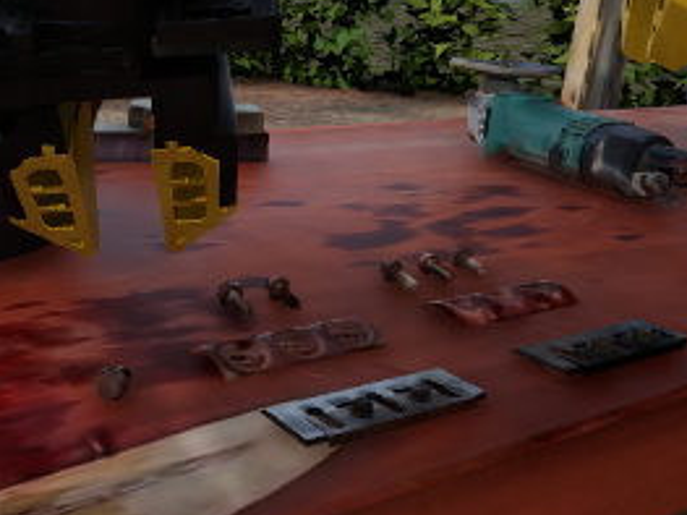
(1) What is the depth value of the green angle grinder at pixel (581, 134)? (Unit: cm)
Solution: about 72.3 centimeters
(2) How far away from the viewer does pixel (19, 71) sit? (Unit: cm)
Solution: about 23.0 centimeters
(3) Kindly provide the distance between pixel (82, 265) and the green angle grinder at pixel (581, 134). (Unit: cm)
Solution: about 43.4 centimeters
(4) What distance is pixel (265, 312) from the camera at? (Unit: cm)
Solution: about 40.7 centimeters
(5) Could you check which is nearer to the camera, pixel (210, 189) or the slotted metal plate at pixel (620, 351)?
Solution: pixel (210, 189)
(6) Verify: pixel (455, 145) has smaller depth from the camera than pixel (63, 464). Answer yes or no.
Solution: no
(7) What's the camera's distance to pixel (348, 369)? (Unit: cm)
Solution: about 35.2 centimeters
